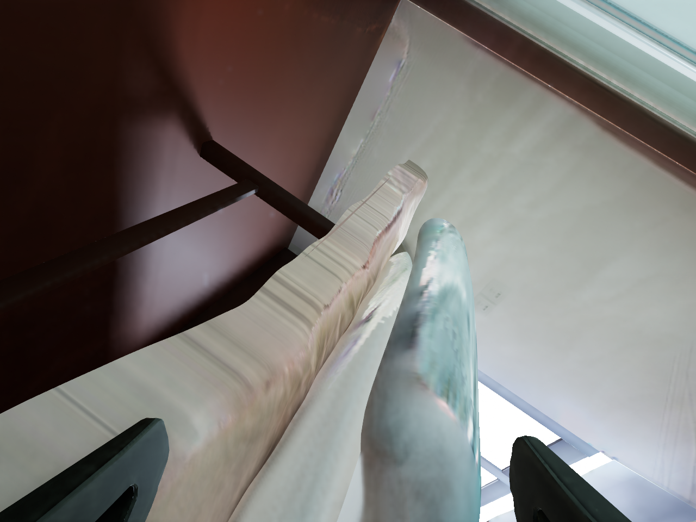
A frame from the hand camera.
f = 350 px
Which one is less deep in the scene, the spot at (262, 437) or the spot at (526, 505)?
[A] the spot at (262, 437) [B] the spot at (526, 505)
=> [B] the spot at (526, 505)
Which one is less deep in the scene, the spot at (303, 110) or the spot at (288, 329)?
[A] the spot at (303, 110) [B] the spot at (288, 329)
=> [B] the spot at (288, 329)
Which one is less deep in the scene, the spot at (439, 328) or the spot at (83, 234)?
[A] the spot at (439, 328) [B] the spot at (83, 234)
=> [A] the spot at (439, 328)
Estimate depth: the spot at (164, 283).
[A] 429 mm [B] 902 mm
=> [B] 902 mm
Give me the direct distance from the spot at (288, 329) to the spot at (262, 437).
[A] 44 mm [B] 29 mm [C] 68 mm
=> [C] 68 mm
